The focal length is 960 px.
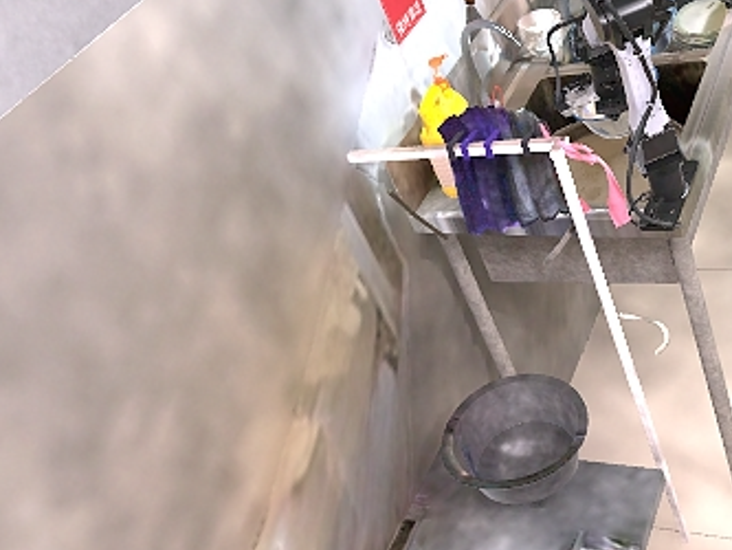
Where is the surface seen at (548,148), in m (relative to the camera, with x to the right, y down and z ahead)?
(0.312, -0.217, 1.625)

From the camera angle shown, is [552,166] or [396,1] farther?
[396,1]

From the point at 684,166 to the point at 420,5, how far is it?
680 millimetres

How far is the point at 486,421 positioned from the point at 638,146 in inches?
27.43

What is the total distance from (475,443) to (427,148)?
645mm

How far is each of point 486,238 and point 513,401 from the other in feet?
1.146

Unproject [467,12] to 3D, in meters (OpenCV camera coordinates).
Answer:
(0.237, -0.616, 2.237)

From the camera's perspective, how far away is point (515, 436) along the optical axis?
2.034m

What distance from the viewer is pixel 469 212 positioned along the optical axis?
6.032 ft

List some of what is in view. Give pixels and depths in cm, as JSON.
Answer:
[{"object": "steel bowl", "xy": [522, 449], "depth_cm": 202.5}]

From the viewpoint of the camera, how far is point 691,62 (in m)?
2.089

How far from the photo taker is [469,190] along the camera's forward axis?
1.815 metres

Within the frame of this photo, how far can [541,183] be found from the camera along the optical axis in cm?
171.6

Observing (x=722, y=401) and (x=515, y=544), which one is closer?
(x=515, y=544)

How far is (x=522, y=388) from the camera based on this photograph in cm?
199.8

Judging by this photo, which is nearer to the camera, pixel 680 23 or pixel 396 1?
pixel 396 1

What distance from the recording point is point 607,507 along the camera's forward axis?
6.032 feet

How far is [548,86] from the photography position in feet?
7.571
